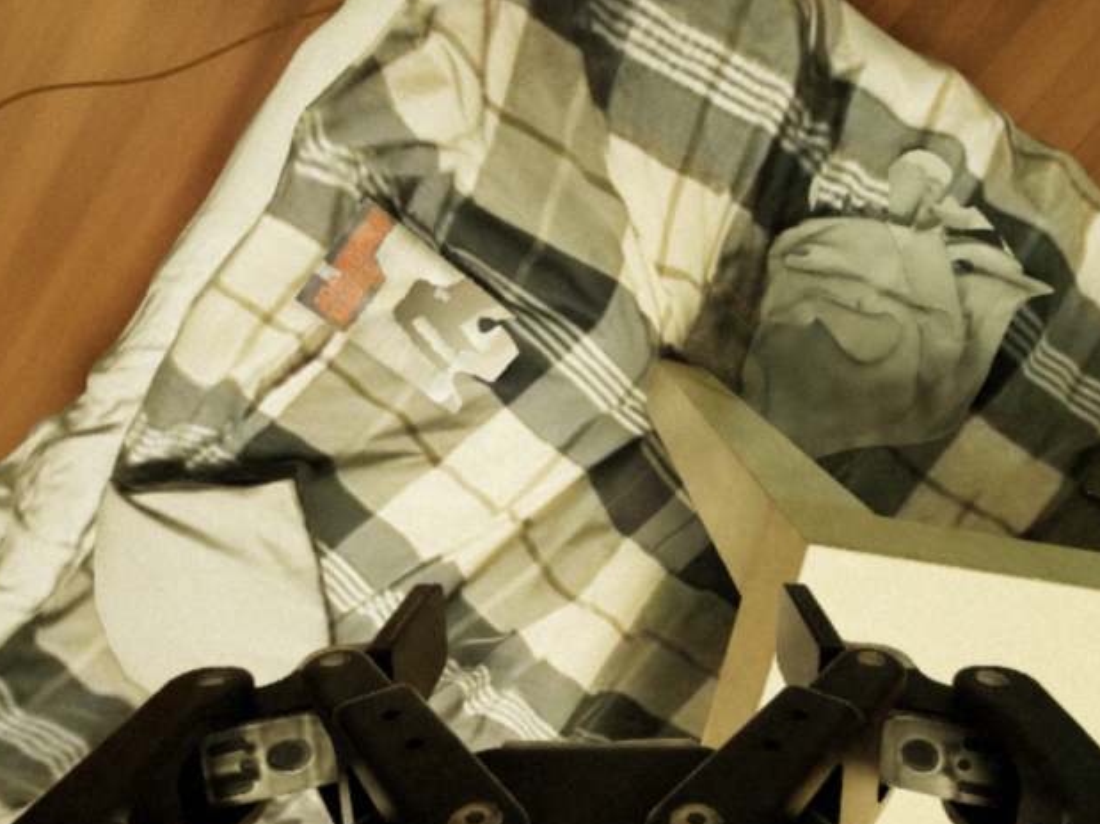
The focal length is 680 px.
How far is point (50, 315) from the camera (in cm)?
119.2
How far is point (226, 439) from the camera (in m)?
0.633
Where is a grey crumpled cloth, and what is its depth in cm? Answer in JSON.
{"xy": [869, 315], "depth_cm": 51.5}
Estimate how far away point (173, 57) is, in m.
1.096
